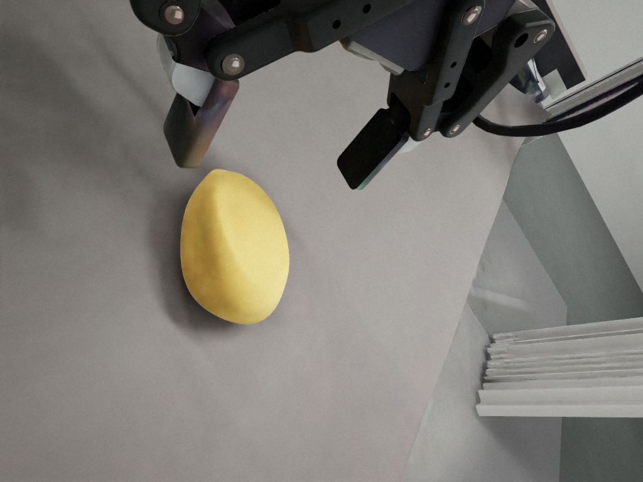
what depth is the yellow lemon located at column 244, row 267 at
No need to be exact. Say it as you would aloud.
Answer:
Seventeen centimetres
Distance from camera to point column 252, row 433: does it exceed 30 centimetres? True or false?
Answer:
False
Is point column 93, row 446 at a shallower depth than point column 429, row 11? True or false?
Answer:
False
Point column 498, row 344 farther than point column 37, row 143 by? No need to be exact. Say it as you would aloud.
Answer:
One hundred sixty-four centimetres
